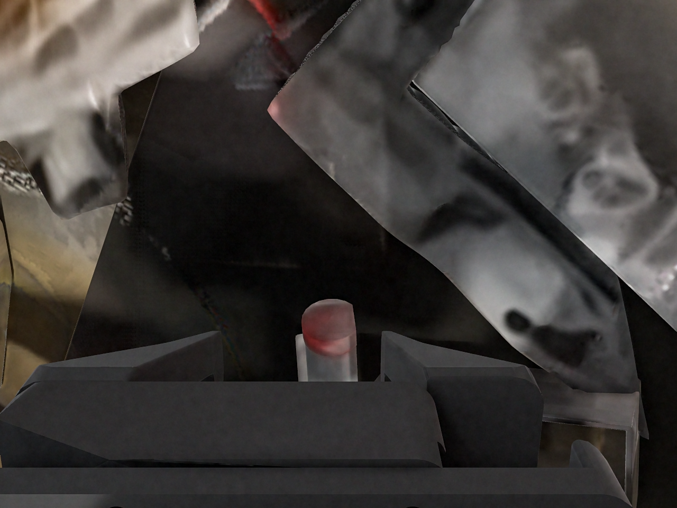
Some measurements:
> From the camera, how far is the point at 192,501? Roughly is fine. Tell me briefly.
Its depth is about 4 in.
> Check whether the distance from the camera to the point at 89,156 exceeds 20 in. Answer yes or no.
no
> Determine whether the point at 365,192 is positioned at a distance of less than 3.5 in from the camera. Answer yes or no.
no
